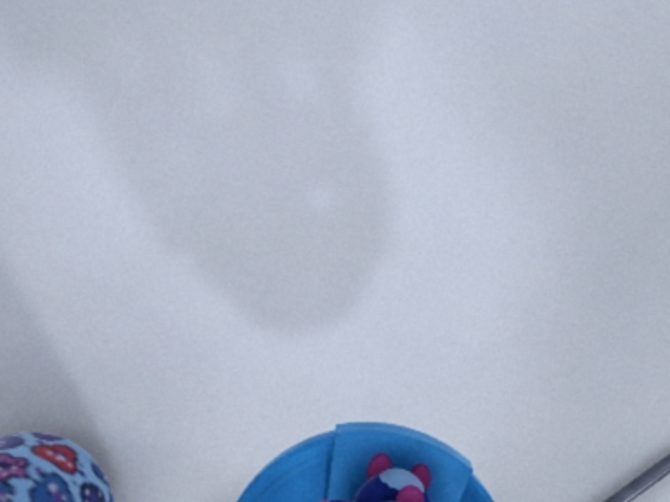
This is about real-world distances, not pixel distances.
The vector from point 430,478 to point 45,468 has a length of 17 centimeters.
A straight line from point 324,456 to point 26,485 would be 14 centimeters long.
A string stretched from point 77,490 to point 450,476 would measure 17 centimeters.
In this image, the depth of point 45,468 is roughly 26 centimeters.
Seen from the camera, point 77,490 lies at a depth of 26 centimeters.
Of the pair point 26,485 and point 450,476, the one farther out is point 26,485.
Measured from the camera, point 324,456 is 17 centimeters away.
